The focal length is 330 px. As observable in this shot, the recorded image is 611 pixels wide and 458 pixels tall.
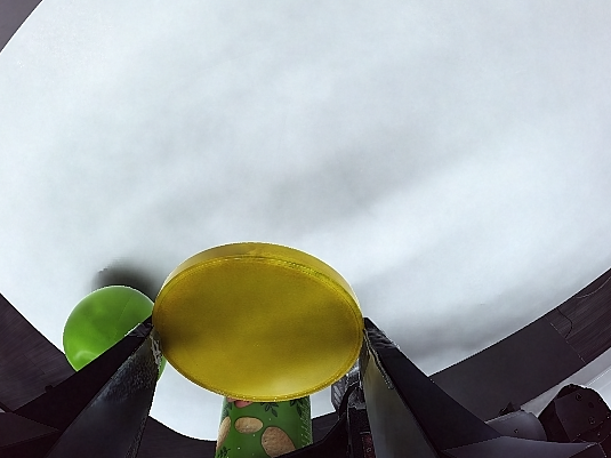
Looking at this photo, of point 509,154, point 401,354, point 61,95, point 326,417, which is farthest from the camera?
point 326,417

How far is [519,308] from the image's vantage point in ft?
0.838

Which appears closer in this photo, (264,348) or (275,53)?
(264,348)

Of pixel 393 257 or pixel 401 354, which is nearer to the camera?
pixel 401 354

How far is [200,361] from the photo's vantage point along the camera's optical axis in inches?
4.09

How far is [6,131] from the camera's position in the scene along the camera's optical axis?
0.498 ft

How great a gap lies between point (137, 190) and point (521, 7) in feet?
0.869

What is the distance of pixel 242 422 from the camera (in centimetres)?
17.6

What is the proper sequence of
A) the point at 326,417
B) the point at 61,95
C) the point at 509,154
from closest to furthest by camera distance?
the point at 61,95 < the point at 509,154 < the point at 326,417

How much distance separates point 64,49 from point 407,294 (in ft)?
0.941

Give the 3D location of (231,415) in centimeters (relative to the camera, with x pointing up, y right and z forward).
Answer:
(-12.2, -4.7, 18.5)

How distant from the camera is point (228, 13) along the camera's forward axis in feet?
0.453

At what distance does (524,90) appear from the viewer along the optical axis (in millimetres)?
161

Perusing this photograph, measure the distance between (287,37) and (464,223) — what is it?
16.2 centimetres

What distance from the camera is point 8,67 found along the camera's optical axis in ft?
0.429

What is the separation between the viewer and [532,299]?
251 millimetres

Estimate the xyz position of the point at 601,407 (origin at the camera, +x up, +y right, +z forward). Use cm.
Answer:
(-13.0, 22.5, 14.5)

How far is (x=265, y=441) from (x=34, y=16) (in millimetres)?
299

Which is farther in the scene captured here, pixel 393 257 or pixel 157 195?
pixel 393 257

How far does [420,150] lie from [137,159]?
0.168 m

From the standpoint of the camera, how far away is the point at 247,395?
0.377 feet

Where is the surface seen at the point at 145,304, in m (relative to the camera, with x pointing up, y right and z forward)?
(-0.052, -0.110, 0.202)

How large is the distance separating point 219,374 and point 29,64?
21.5cm
